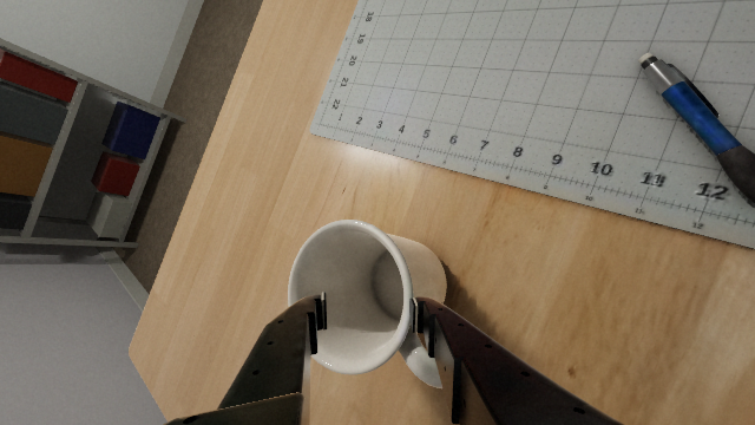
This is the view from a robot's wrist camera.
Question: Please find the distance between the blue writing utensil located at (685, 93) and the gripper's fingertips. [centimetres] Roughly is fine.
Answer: 21

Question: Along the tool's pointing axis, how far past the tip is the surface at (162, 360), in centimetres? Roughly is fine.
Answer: 23

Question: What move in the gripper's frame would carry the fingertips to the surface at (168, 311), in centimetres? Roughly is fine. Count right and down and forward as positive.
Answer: [-30, 15, 26]

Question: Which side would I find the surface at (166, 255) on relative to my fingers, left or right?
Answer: left

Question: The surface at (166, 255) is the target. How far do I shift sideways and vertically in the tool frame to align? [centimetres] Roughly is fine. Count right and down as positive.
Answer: [-32, 8]

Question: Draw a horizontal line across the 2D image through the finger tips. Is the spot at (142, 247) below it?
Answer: No.

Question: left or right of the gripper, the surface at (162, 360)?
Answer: left

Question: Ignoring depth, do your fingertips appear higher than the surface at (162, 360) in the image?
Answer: Yes.

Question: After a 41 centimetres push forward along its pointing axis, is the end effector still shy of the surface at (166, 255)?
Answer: No.

